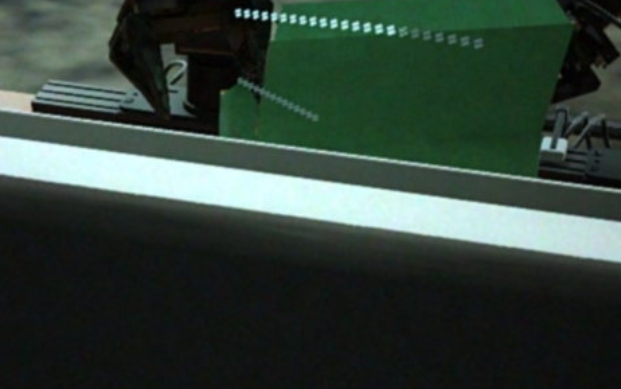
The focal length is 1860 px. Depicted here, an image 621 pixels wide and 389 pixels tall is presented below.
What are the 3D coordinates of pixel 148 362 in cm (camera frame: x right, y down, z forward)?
(-9.2, 9.6, 105.9)

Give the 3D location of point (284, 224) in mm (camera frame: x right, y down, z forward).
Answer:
(-15, 17, 1049)

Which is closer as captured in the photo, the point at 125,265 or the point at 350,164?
the point at 125,265

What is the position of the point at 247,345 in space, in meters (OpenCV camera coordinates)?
(-0.035, 0.084, 1.039)

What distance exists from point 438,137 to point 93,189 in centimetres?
47.8

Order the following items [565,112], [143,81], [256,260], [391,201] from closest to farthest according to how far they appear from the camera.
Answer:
1. [256,260]
2. [391,201]
3. [143,81]
4. [565,112]

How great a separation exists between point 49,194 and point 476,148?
52.6 cm

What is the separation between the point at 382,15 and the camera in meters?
1.400

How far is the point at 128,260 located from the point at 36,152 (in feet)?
0.404

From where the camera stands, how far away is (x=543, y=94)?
148.4 cm

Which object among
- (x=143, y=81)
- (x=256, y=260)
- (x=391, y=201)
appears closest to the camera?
(x=256, y=260)

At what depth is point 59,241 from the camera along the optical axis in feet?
3.398

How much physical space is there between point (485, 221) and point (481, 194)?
37 mm

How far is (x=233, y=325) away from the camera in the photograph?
3.395 feet

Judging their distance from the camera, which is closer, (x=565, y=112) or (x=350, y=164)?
(x=350, y=164)

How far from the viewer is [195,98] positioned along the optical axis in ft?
6.459

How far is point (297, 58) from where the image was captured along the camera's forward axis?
54.83 inches

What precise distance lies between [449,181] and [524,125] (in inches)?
16.66

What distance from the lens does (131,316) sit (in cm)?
104.8

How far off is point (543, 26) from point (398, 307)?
47.7 centimetres

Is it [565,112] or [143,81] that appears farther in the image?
[565,112]

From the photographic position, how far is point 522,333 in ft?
3.269

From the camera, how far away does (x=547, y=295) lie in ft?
3.250
